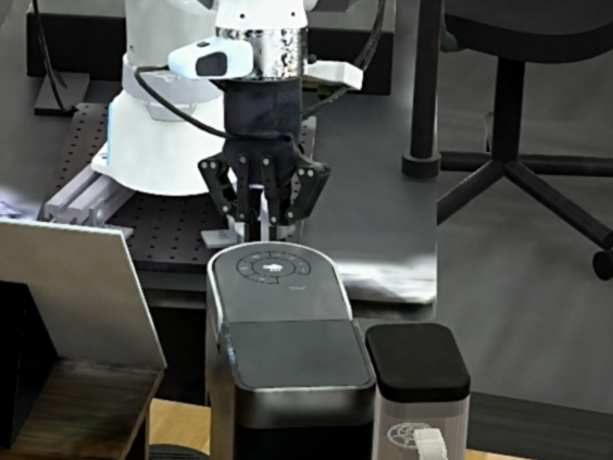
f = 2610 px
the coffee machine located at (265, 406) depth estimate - 7.1 feet
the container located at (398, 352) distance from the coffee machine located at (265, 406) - 0.5 feet
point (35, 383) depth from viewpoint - 7.9 feet
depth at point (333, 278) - 7.8 feet
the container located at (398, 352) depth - 7.3 feet
